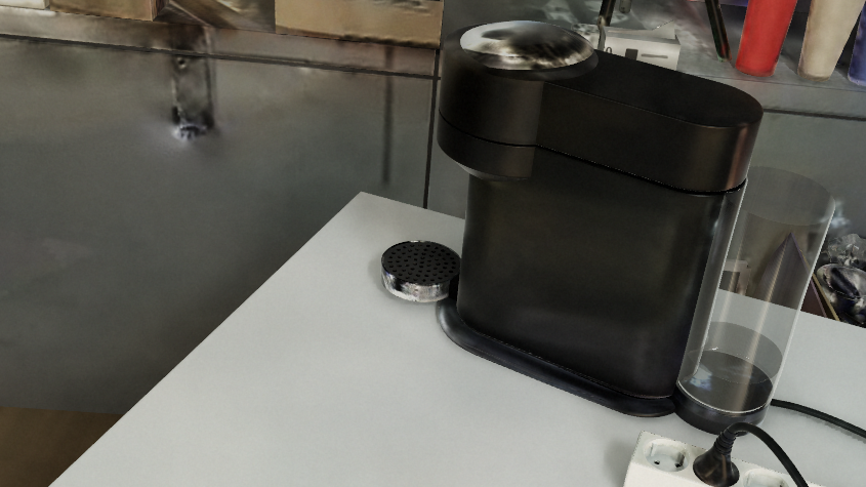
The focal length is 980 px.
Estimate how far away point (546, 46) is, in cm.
84.2
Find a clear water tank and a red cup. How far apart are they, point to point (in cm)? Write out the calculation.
Clear water tank: pixel (741, 307), depth ≈ 84.1 cm
Red cup: pixel (757, 47), depth ≈ 155.4 cm
Offset in the image plane ≈ 42.9 cm
Depth offset = 155.4 − 84.1 = 71.3 cm
Distance = √(offset in the image plane² + depth offset²) = √(42.9² + 71.3²) = 83.2 cm
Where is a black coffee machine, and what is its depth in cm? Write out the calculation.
Pixel: (581, 238)
Edge pixels: (601, 50), (605, 406)
Size in pixels = √((605 − 601)² + (406 − 50)²) = 356 px
Actual size ≈ 33.4 cm
Depth = focal length × actual size ÷ size in pixels = 980 × 33.4 ÷ 356 = 91.9 cm
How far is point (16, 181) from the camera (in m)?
1.628
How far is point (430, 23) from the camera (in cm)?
150.2
